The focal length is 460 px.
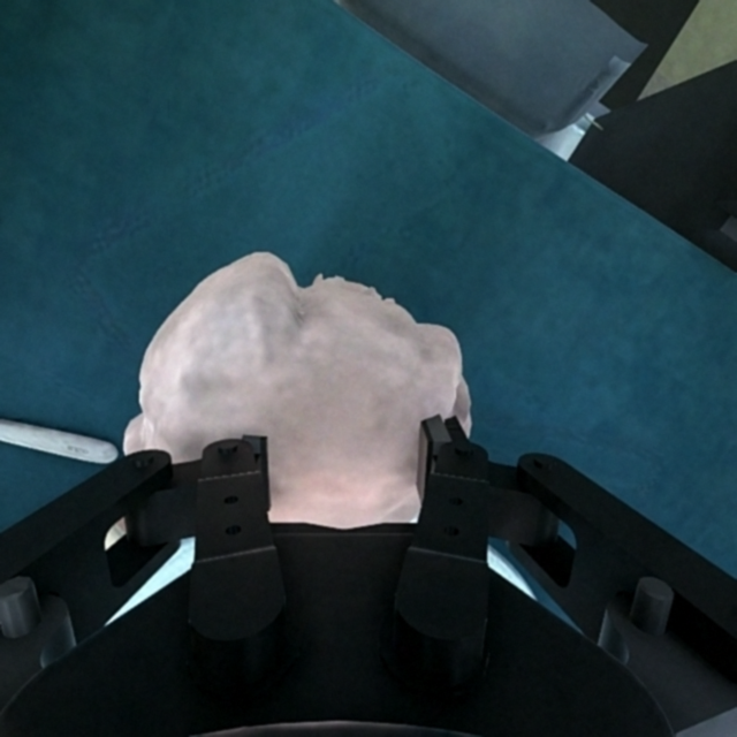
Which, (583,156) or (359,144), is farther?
(583,156)

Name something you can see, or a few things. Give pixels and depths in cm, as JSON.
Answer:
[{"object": "white toothbrush", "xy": [104, 450], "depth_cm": 28.9}]

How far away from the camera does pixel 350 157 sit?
0.252m

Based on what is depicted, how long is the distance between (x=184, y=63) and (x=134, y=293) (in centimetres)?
12.4

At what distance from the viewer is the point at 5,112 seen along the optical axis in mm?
238

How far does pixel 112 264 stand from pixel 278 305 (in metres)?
0.191

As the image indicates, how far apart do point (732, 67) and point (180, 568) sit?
1.646 ft

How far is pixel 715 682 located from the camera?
66 mm

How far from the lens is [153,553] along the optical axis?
0.106 metres

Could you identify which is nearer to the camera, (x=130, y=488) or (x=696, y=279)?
(x=130, y=488)

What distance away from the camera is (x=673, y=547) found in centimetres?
8.3

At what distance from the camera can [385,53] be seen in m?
0.238

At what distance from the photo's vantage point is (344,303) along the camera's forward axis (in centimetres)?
13.4

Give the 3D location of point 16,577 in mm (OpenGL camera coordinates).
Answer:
(-55, -33, -72)

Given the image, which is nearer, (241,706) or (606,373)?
(241,706)

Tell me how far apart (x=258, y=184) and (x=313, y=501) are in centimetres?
19.0

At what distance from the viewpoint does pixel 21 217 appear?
0.253m

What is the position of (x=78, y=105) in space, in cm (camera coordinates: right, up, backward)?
(-15.0, 13.6, -23.8)
